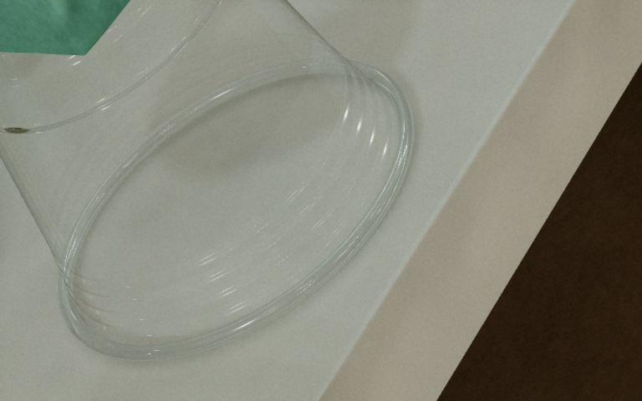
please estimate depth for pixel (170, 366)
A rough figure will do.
About 0.5 meters

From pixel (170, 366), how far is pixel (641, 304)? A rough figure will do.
About 1.1 meters

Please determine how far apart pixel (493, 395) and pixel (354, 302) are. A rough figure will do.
About 1.1 meters

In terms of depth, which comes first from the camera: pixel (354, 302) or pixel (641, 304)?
Pixel (354, 302)

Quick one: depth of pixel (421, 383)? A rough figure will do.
About 0.4 meters

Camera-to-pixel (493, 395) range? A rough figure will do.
About 1.6 meters

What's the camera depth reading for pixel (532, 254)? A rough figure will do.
About 1.7 meters

